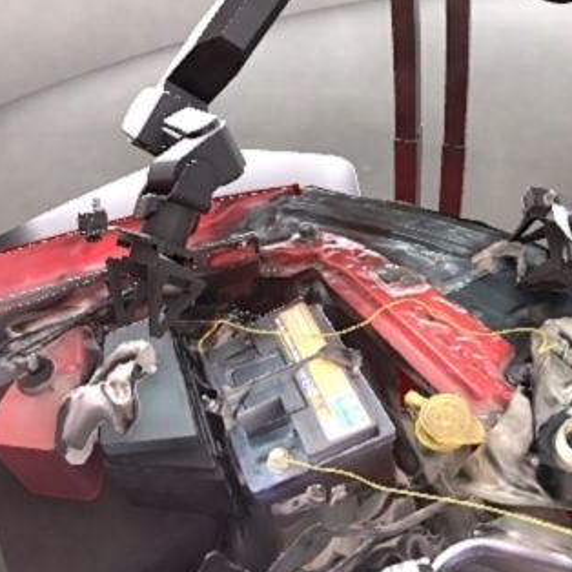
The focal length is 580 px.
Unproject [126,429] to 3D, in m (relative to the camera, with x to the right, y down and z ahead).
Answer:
(-0.170, 0.151, 0.590)

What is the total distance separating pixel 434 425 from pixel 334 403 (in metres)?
0.131

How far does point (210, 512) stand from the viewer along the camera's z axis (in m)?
0.663

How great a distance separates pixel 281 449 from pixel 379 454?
11.9cm

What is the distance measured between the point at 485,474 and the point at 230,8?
2.363ft

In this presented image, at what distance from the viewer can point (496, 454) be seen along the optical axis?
1.789ft

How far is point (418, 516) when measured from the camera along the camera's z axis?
620 millimetres

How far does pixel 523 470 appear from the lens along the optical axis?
1.730 feet

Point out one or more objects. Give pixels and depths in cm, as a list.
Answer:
- white dirty rag (75, 414): 58.0 cm
- black box (212, 485): 60.6 cm

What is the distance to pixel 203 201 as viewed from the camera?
25.07 inches

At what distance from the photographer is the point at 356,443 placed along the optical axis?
611 millimetres

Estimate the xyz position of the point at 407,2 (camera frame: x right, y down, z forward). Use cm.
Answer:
(20.9, -48.6, 90.3)

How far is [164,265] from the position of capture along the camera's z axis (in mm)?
586

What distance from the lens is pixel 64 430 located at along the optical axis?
582 mm
